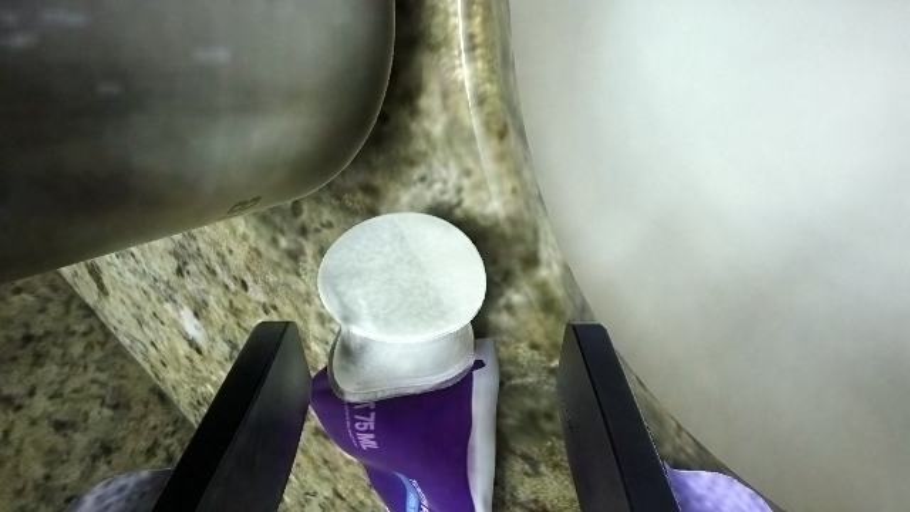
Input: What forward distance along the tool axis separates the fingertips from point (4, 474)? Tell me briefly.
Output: That'd be 4.0 cm.
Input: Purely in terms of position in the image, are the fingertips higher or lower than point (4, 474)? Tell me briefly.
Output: The fingertips are higher in the image.
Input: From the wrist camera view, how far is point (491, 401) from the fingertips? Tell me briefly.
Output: The fingertips are 3.9 cm from point (491, 401).
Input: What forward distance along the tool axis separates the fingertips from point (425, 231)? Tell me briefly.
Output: Point (425, 231) is 1.3 cm ahead.
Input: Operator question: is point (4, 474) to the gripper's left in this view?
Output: Yes.
